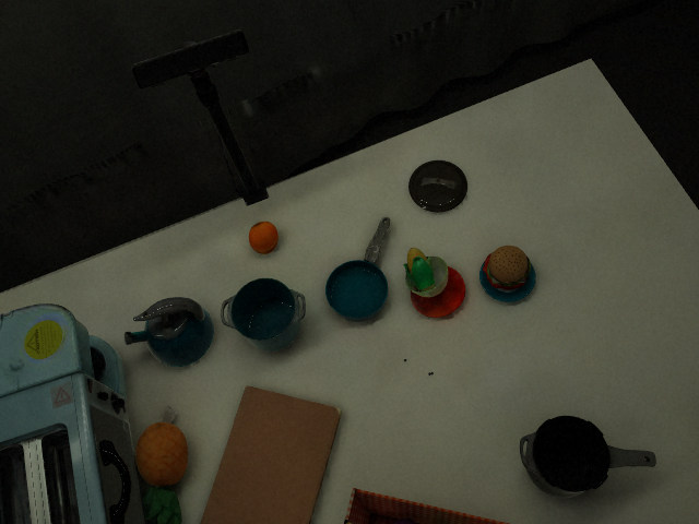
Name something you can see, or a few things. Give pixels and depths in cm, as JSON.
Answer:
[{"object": "teal pot", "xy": [263, 323], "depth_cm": 129.3}, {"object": "teal kettle", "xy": [188, 352], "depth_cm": 125.0}, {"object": "toy hamburger", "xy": [506, 271], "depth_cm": 121.0}, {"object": "black saucepan", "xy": [560, 443], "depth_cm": 114.1}, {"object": "dark brown pot lid", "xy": [427, 181], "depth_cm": 135.3}, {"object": "brown cutting board", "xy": [255, 457], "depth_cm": 118.1}]

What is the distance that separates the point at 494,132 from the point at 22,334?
0.932 metres

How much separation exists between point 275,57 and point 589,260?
3.227 feet

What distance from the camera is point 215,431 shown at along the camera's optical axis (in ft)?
4.018

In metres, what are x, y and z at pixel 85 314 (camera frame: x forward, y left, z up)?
(1.348, 0.504, -0.101)

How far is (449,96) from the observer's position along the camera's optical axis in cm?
237.2

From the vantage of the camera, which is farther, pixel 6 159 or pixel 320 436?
pixel 6 159

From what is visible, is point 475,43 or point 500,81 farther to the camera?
point 500,81

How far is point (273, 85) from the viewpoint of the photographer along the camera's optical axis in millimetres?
1898

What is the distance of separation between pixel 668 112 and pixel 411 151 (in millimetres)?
1250

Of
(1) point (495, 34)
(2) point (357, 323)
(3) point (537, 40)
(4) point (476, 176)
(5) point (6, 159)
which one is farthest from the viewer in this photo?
(3) point (537, 40)

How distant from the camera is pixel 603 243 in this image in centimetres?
127.7

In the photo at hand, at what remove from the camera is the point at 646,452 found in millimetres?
1065

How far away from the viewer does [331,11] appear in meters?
1.775

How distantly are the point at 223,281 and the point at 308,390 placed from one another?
27.4 centimetres

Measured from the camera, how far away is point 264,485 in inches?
45.72

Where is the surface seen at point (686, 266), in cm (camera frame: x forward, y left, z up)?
(124.1, -59.3, -0.9)

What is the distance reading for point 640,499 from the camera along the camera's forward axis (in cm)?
109.9
